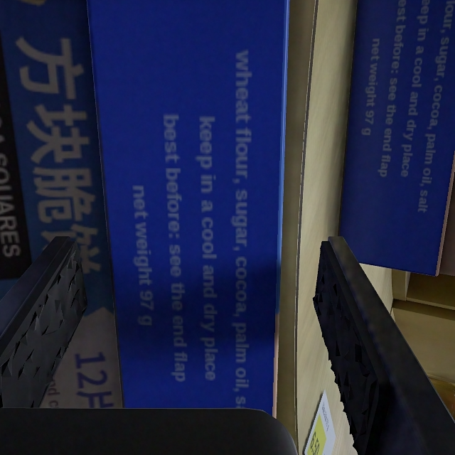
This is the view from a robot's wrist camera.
[request] the point at column 83, row 23 less than 0.2 meters from the end effector fingertips
[reply] Yes.
[request] Along the gripper's pointing direction, how far is the fingertip plane from the point at column 313, row 320 in m?
[reply] About 0.054 meters.
[request] Estimate the distance between the fingertips and the point at column 340, row 37. (in m)
[reply] About 0.116 meters.
[request] How far must the arm move sideways so the gripper is aligned with the point at column 313, row 320 in m?
[reply] 0.047 meters right.
[request] In the wrist camera, up or down from the end effector centerline, how far is the point at column 313, row 320 in m?
[reply] 0.061 meters down.
